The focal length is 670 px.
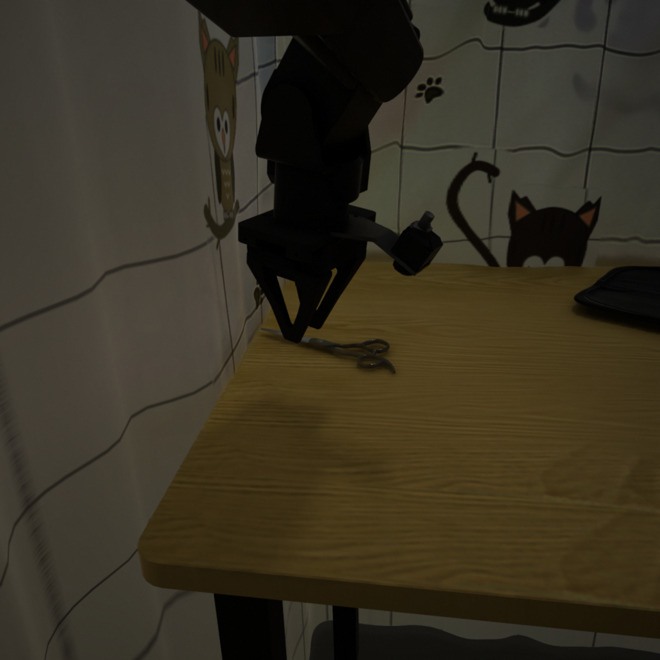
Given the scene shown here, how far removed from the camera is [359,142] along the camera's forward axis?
1.634 ft

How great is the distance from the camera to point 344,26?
303 mm

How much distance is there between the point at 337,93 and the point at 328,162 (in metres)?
0.051

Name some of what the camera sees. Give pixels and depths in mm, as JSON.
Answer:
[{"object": "black tool case", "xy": [613, 290], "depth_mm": 819}, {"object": "silver scissors", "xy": [323, 344], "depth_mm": 696}]

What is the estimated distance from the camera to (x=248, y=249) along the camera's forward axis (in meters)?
0.507

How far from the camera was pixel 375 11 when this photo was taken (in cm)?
33.5

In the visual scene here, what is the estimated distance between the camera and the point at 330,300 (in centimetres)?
55.0

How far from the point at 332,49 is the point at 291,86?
105mm

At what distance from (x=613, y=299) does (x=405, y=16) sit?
527 mm

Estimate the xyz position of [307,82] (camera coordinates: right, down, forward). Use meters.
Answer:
(-0.015, -0.163, 0.438)

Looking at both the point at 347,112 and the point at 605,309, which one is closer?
the point at 347,112

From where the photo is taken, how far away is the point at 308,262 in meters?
0.486

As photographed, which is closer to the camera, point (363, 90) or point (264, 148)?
point (363, 90)

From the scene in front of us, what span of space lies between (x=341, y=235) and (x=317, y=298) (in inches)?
2.15

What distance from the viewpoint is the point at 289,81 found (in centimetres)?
44.5

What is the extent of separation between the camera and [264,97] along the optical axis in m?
0.460

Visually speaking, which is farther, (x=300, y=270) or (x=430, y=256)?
(x=300, y=270)

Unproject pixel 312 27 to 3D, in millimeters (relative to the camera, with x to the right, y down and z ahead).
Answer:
(-8, -137, 301)
